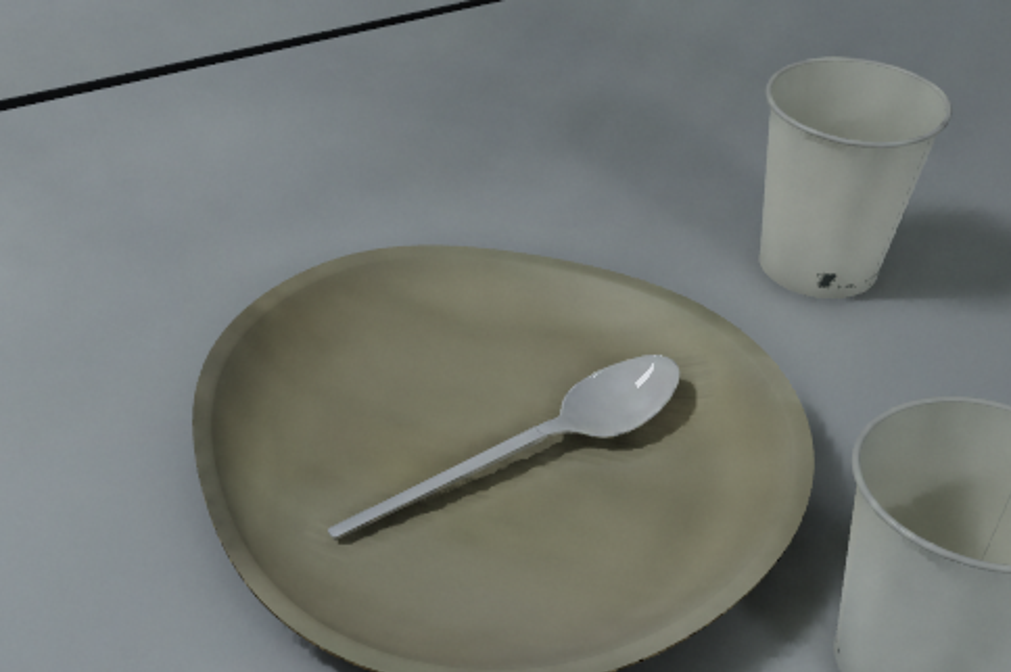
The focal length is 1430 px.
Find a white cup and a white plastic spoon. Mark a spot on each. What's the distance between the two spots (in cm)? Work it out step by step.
White cup: pixel (840, 232), depth ≈ 63.4 cm
White plastic spoon: pixel (636, 401), depth ≈ 59.4 cm
Difference across the image ≈ 12.3 cm
Depth difference = 63.4 - 59.4 = 4.0 cm
Total distance = sqrt(difference across the image^2 + depth difference^2) = sqrt(12.3^2 + 4.0^2) = 12.9 cm
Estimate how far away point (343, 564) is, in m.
0.53
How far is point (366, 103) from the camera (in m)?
0.81
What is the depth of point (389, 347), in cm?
62.6
